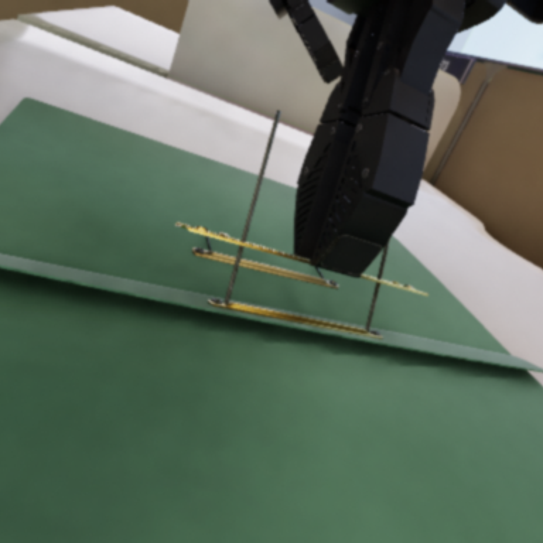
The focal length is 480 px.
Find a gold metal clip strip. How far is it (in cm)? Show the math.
Location: (222, 235)
Edges: (176, 223), (310, 261)
Apparent size = √((310 - 176)² + (261 - 223)²) = 139 px
Physical size ≈ 6.6 cm
Depth = focal length × physical size / apparent size = 480 × 6.6 / 139 = 22.8 cm
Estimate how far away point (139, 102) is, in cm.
58.0
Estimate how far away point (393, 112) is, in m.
0.208
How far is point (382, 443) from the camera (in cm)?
19.5
